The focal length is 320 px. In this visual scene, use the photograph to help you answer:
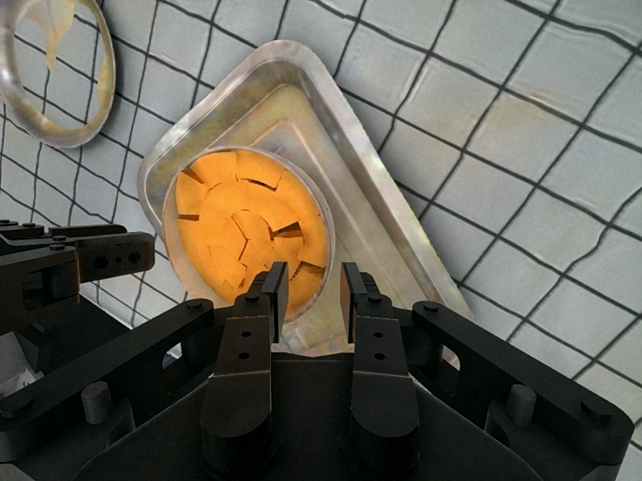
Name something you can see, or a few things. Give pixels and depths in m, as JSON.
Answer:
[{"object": "round dish", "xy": [62, 10], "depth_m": 0.257}]

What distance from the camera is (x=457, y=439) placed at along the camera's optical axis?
2.40 inches

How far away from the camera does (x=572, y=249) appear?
0.196m

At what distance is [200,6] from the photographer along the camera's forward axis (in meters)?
0.222

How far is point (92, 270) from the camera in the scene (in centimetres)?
15.4

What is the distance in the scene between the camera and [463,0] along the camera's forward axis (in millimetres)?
179

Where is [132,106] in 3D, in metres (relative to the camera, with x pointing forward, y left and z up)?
(0.261, 0.154, 0.109)

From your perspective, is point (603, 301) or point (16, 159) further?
point (16, 159)

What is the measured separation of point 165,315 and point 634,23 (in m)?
0.254

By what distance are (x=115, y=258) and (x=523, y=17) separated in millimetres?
250

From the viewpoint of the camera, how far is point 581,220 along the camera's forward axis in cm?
19.0

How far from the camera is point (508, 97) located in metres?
0.185

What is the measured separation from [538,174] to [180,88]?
0.255 meters

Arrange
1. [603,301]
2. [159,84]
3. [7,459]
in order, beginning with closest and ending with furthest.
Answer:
[7,459], [603,301], [159,84]

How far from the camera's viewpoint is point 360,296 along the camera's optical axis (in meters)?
0.116

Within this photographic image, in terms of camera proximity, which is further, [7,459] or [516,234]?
[516,234]

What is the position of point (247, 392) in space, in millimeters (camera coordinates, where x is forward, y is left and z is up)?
(60, 14, -29)

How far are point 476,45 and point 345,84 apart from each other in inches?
3.08
